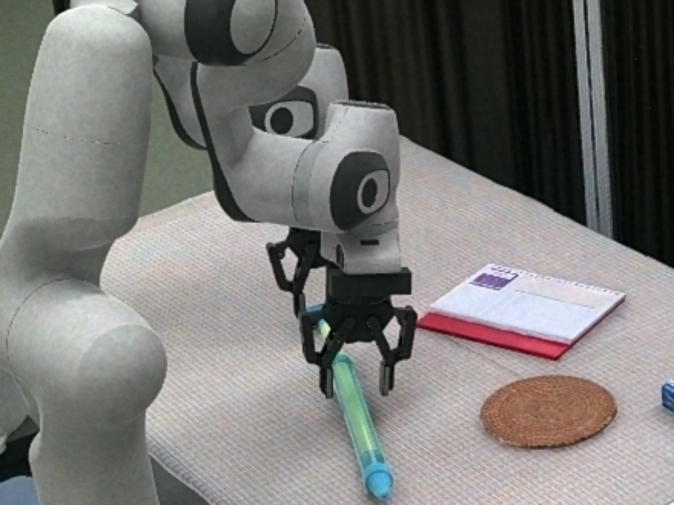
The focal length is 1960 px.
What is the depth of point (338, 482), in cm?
218.6
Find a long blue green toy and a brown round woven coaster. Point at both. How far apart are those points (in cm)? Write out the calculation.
Long blue green toy: pixel (360, 432), depth ~ 221.8 cm
Brown round woven coaster: pixel (524, 404), depth ~ 228.0 cm
Gap in the image plane ~ 19.0 cm
Depth gap = 228.0 - 221.8 = 6.2 cm
Straight-line distance = sqrt(gap in the image plane**2 + depth gap**2) = sqrt(19.0**2 + 6.2**2) = 20.0 cm
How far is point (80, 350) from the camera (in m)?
1.691
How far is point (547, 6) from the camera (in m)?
3.047
